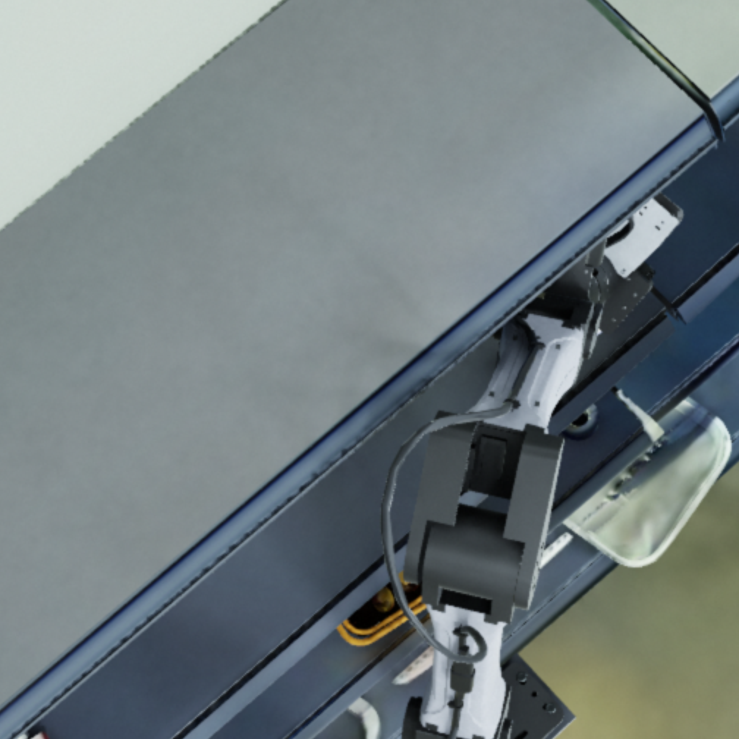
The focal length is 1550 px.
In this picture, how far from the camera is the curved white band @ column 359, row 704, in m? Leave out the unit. 2.20
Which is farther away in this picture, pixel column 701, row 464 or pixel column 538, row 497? pixel column 701, row 464
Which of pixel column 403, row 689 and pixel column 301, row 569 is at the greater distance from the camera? pixel column 403, row 689
